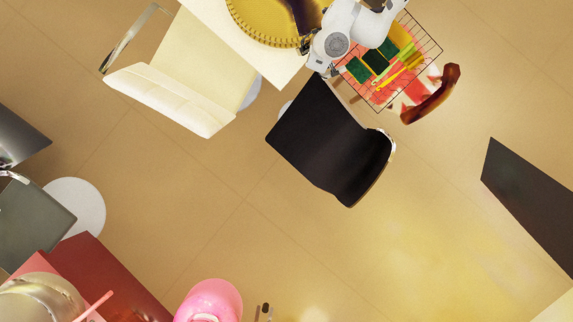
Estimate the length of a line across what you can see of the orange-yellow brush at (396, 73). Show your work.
True size ≈ 23.2 cm
Endpoints: (376, 89), (422, 54)
Apparent size = sqrt((422 - 376)^2 + (89 - 54)^2) = 58 px
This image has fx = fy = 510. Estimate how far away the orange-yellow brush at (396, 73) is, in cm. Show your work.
Distance from the camera = focal length * true size / apparent size = 510 * 23.2 / 58 = 204.0 cm
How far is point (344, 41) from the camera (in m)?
1.394
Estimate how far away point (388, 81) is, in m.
2.126
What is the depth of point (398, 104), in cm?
215.3
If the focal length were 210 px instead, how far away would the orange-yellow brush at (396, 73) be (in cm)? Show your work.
Distance from the camera = focal length * true size / apparent size = 210 * 23.2 / 58 = 84.0 cm
